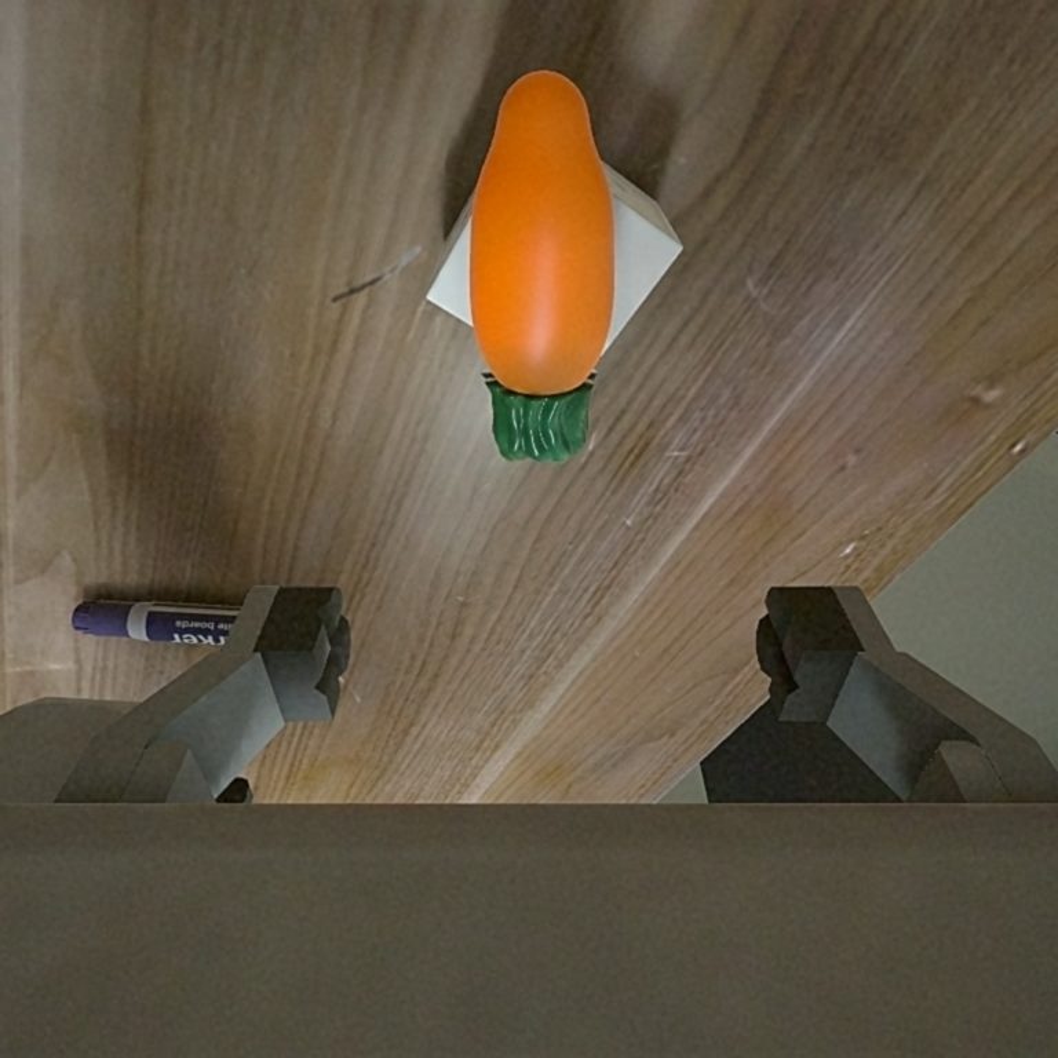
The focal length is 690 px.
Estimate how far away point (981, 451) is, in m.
0.290
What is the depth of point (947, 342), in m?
0.261
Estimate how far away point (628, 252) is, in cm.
19.2
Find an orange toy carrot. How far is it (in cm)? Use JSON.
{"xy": [555, 161], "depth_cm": 15.0}
